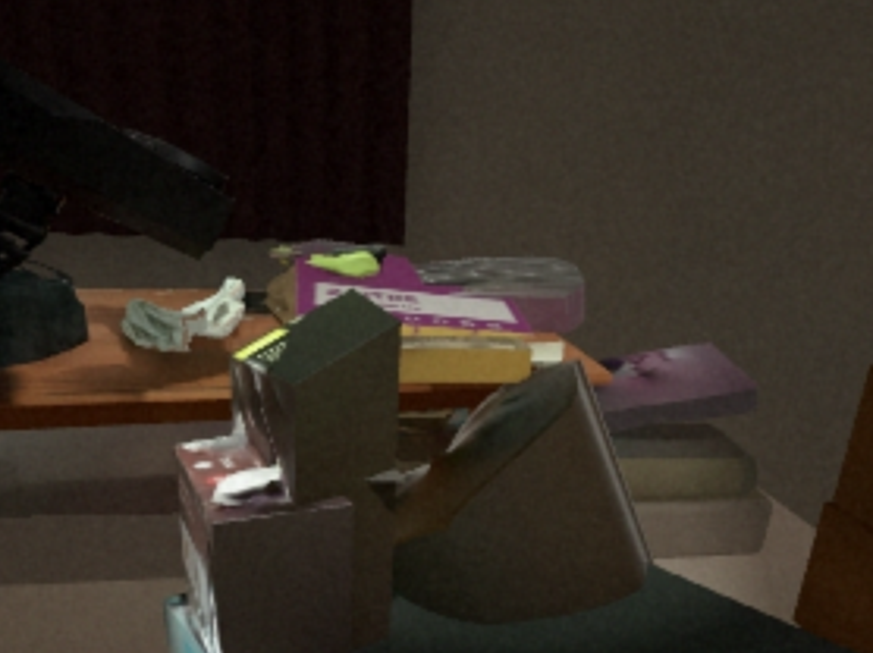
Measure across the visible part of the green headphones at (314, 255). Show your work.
Physical span ≈ 19.1 cm
Edges: (270, 251), (382, 262)
Apparent span = √((382 - 270)² + (262 - 251)²) = 113 px
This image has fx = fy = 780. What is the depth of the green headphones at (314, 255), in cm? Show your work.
Distance from the camera = focal length · physical span / apparent span = 780 · 19.1 / 113 = 131.8 cm
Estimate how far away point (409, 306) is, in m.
1.319
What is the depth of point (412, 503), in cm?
107.9
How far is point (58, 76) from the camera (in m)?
2.499
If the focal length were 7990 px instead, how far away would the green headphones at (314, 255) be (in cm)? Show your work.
Distance from the camera = focal length · physical span / apparent span = 7990 · 19.1 / 113 = 1350.5 cm
